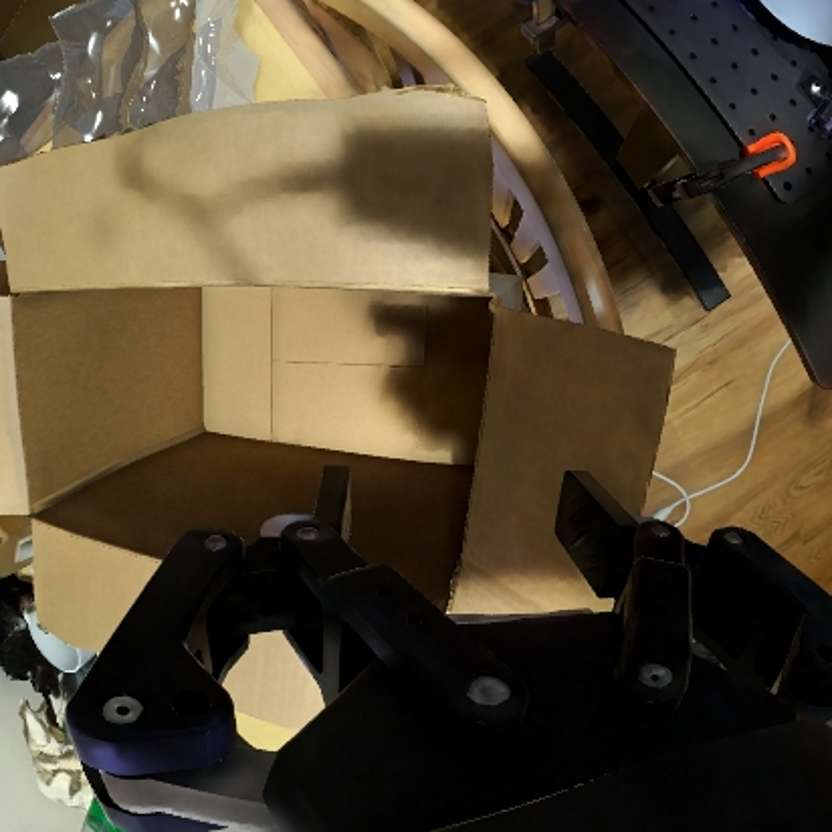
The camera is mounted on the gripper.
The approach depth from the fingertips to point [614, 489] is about 2 centimeters.
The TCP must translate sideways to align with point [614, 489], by 7 centimeters right.
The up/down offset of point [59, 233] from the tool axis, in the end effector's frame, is 8 centimeters up.
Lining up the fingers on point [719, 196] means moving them 26 centimeters right and 12 centimeters up.
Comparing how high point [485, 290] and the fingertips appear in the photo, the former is higher.
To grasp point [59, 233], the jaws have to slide left.
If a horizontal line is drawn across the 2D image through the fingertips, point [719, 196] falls above it.
